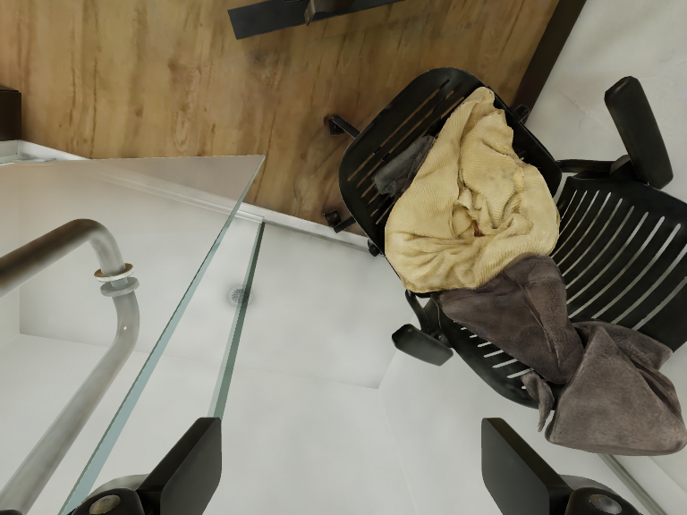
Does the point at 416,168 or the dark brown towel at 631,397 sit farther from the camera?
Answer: point at 416,168
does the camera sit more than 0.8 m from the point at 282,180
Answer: Yes
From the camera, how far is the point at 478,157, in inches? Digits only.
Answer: 29.5
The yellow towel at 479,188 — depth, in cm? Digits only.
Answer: 75.4
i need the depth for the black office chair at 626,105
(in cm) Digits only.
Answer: 54.1
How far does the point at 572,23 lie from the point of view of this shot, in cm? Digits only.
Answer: 103.0
